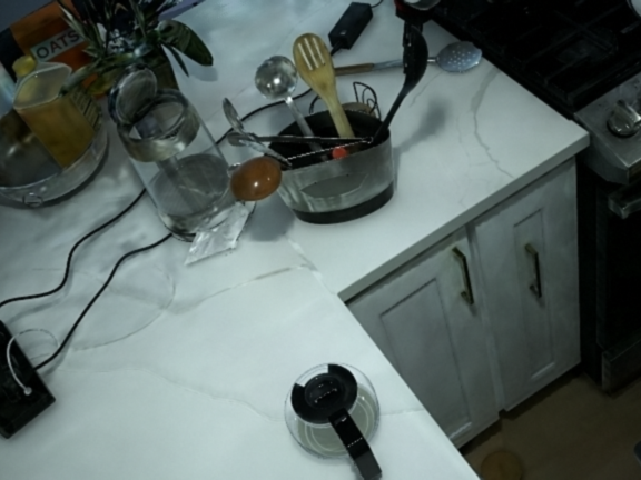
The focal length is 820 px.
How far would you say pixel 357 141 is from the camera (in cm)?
132.9

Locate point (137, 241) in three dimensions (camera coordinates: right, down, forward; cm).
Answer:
(-33.4, 0.3, 149.4)

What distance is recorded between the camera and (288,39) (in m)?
1.75

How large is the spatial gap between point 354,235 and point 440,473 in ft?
1.44

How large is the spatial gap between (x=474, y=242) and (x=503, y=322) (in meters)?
0.28

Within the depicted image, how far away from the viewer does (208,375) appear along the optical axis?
1274mm

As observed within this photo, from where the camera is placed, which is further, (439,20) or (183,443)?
(439,20)

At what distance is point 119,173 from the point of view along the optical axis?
1.62 m

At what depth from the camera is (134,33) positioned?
1.63 metres

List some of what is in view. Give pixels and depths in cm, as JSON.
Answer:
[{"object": "large metal bowl", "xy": [39, 176], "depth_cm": 167.9}, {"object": "cooking utensil", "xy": [469, 62], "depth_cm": 155.8}, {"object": "potted plant", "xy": [190, 46], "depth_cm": 158.9}, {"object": "black stove grate", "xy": [584, 89], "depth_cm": 139.8}]

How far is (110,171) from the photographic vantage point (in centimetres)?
163.5

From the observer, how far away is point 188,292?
138.7cm

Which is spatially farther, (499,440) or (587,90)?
(499,440)

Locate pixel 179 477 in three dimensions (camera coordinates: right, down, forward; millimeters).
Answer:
(-202, 341, 1178)

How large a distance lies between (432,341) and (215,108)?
63.8cm

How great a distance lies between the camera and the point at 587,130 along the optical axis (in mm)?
1392

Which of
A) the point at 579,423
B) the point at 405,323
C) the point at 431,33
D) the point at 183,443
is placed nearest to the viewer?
the point at 183,443

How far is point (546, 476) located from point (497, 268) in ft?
2.29
